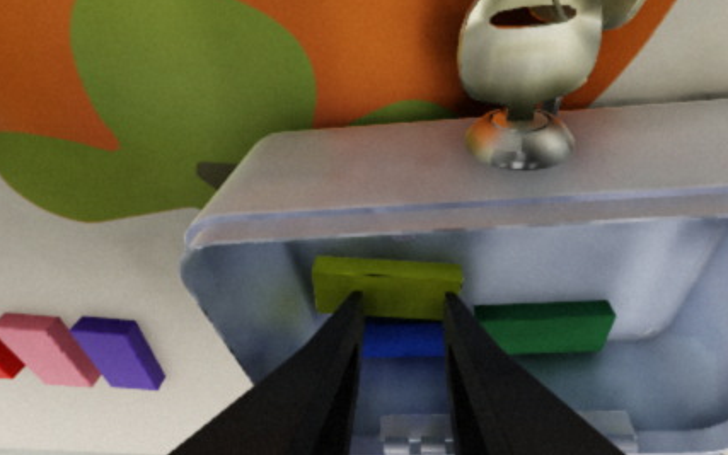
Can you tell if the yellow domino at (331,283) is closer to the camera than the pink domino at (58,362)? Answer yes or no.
Yes.
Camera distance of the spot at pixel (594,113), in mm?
64 millimetres.
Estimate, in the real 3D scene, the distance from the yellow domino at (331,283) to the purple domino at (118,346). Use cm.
Roughly 10.1 centimetres.
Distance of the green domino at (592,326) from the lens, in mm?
Maybe 107 millimetres.
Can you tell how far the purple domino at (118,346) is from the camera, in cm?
I'd say 15.4 centimetres.
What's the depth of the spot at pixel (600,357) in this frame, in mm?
Approximately 117 millimetres.
